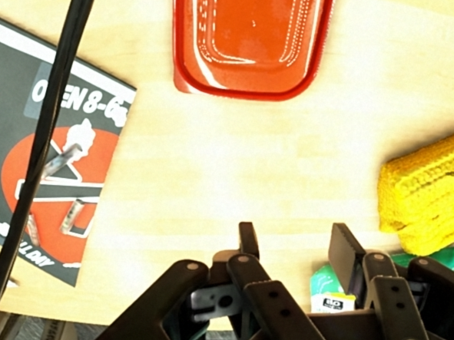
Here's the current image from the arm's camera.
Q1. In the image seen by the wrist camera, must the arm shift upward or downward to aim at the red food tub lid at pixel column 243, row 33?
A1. Up.

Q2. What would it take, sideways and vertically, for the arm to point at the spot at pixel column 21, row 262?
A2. 34.3 cm to the left; 14.8 cm down.

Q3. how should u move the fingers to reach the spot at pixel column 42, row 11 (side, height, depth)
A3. 18.8 cm to the left; 15.4 cm up; 10.0 cm forward.

